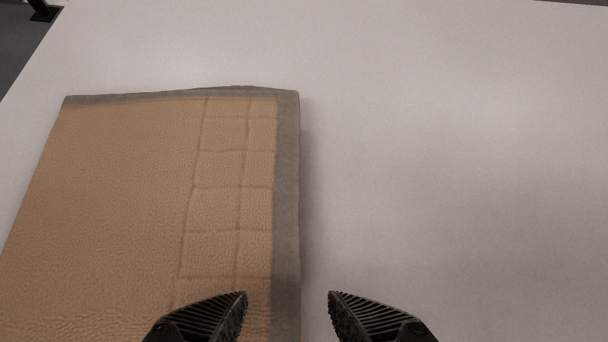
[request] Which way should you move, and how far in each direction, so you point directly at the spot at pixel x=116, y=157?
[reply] left: 12.6 cm, up: 7.6 cm
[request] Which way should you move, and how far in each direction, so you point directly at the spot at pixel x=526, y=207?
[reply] right: 18.0 cm, up: 3.8 cm
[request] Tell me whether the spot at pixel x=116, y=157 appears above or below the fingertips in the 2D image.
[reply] above
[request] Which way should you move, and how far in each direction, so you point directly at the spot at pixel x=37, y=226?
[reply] left: 17.0 cm, up: 2.9 cm
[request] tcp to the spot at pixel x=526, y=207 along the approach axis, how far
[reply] ~6.7 cm
